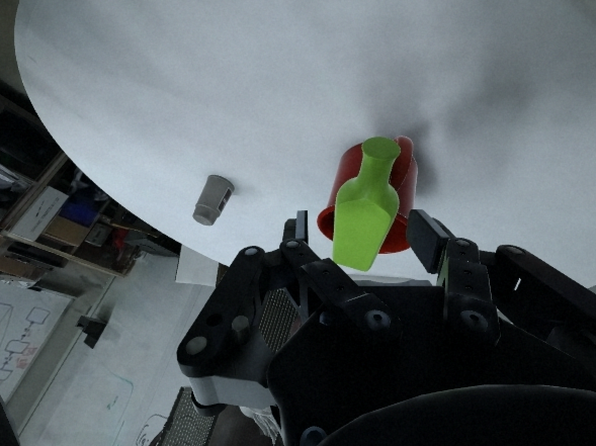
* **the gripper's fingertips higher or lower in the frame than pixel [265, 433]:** Higher.
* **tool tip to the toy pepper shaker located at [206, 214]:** 26 cm.
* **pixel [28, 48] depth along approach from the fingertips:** 17 cm.
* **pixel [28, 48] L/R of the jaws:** Left.
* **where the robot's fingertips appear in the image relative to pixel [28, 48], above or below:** Below.
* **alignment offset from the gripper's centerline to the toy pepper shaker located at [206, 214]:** Left 17 cm / down 8 cm.
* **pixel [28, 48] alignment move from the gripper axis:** Left 32 cm / up 11 cm.
